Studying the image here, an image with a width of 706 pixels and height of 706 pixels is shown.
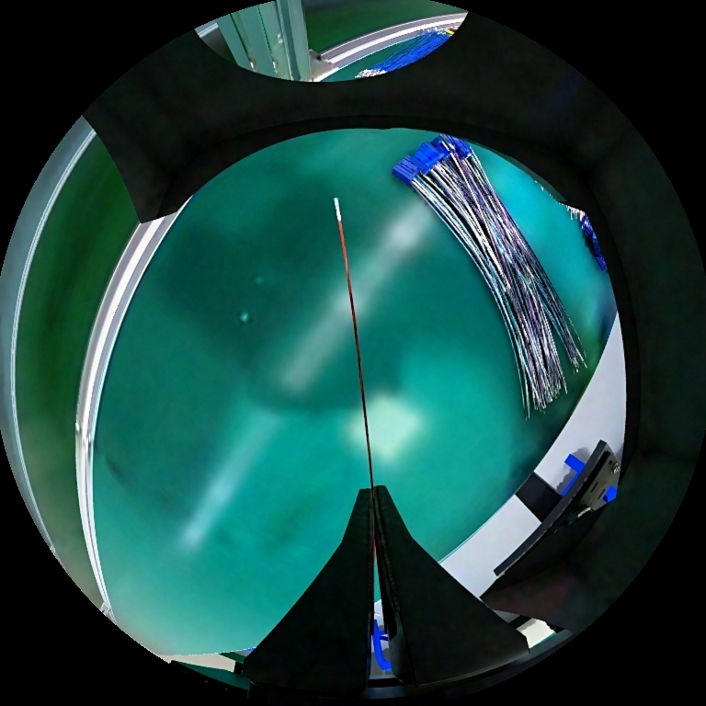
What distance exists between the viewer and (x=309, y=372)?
168 mm

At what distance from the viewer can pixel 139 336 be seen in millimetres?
164

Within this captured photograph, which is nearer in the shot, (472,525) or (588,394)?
(472,525)

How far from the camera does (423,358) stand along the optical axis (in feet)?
0.553

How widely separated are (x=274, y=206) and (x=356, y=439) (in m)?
0.183

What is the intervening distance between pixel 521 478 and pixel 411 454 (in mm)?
127

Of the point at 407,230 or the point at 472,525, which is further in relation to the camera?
the point at 472,525

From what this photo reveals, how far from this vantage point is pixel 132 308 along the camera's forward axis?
0.528 ft

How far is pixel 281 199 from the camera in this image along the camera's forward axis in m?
0.156

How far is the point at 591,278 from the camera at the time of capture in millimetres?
163

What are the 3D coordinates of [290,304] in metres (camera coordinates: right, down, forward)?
(-0.043, -0.033, 0.164)

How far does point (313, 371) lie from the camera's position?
0.168m

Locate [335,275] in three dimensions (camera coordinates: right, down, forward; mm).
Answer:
(-12, -52, 162)

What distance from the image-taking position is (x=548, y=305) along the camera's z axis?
0.166 meters

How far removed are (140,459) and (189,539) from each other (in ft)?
0.360

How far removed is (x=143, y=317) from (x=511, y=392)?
31.8 centimetres
